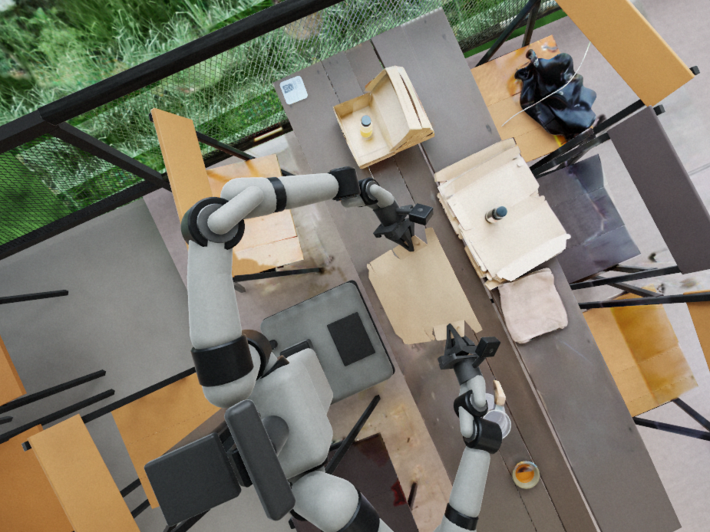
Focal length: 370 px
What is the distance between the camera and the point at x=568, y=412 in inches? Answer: Roughly 43.5 in.
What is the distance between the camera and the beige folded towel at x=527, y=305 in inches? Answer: Roughly 43.8 in.
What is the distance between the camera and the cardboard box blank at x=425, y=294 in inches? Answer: Roughly 37.0 in.
